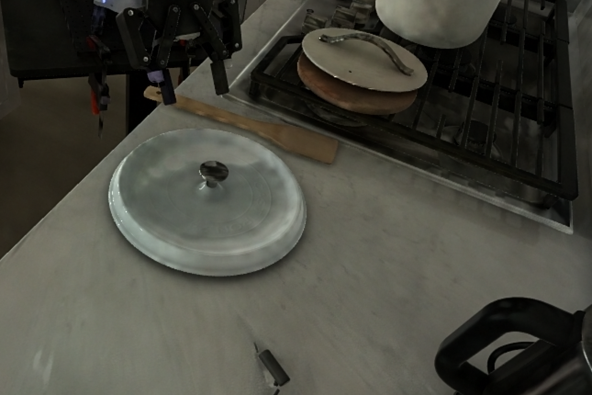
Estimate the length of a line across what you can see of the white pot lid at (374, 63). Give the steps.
Actual size ≈ 19.9 cm
Endpoints: (303, 40), (425, 80)
Apparent size = √((425 - 303)² + (80 - 40)²) = 128 px
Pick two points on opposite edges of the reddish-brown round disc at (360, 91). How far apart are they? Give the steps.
Actual size ≈ 16.8 cm
Endpoints: (297, 71), (407, 107)
Apparent size = √((407 - 297)² + (107 - 71)²) = 116 px
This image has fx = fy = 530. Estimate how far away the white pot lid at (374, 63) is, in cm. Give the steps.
Distance from the camera = focal length × actual size / apparent size = 530 × 19.9 / 128 = 82.4 cm
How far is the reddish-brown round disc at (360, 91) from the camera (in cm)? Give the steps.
Distance from the camera = focal length × actual size / apparent size = 530 × 16.8 / 116 = 76.8 cm
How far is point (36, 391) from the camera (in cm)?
46.5
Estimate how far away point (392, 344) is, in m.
0.55
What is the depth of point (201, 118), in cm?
77.1
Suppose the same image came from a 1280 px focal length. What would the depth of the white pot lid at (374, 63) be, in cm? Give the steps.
Distance from the camera = focal length × actual size / apparent size = 1280 × 19.9 / 128 = 199.0 cm
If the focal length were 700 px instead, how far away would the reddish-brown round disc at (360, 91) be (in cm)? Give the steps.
Distance from the camera = focal length × actual size / apparent size = 700 × 16.8 / 116 = 101.4 cm
